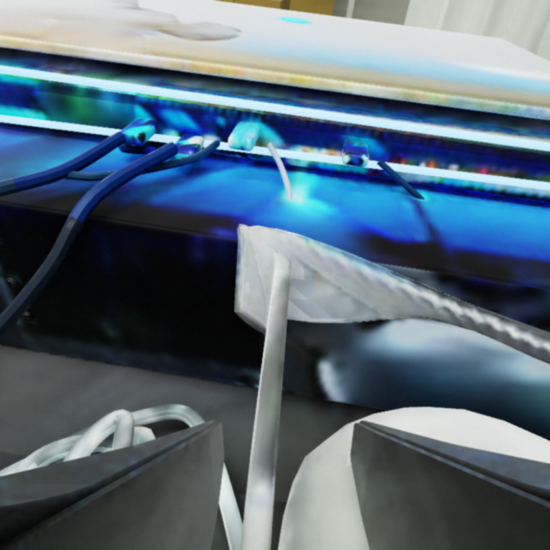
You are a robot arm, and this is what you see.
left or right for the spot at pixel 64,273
left
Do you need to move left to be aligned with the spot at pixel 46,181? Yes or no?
yes
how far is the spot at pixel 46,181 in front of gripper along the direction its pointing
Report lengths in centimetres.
9.7 cm
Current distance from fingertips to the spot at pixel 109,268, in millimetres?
122 mm
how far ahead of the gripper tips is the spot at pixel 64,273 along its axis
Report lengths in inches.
3.9 in
